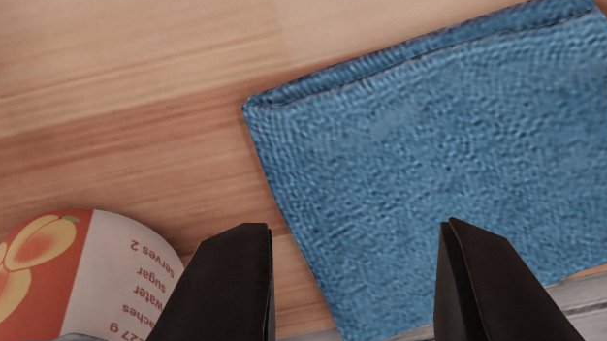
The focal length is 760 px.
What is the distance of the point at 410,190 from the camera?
0.235m

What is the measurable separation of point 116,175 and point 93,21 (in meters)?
0.052

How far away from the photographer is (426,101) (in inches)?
8.41

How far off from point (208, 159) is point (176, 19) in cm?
4.7

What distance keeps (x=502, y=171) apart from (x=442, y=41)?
0.049m

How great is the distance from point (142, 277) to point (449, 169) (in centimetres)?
9.9

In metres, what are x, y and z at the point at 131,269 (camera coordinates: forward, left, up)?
(0.232, 0.052, -0.030)

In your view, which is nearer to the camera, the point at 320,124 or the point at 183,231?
the point at 320,124

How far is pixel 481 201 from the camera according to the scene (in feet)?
0.789

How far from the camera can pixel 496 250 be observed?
122 mm

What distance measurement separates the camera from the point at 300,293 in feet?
0.896

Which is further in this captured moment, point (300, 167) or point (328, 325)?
point (328, 325)

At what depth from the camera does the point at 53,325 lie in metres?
0.206

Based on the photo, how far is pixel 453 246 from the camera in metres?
0.125

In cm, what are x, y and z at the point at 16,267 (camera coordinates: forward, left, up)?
(22.7, 8.4, -2.9)

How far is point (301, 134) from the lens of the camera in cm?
21.7

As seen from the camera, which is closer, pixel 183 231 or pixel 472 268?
pixel 472 268
